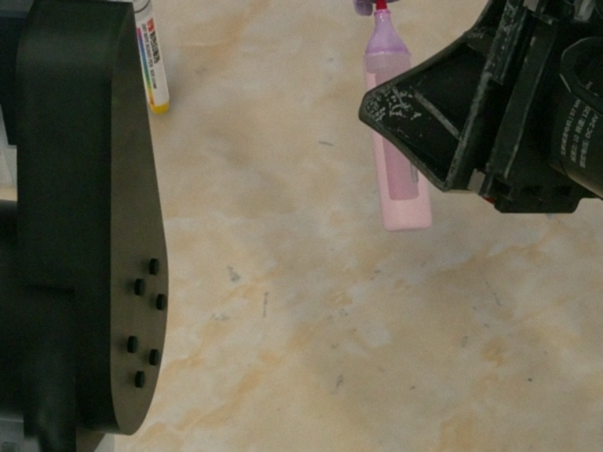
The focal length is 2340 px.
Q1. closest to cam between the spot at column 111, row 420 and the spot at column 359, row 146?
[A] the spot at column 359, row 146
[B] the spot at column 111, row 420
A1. [B]

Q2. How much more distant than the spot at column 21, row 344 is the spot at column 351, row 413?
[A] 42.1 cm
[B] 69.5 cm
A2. [A]

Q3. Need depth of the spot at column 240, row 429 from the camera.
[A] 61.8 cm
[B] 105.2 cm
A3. [B]

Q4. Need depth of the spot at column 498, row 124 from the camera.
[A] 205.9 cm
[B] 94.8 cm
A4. [B]

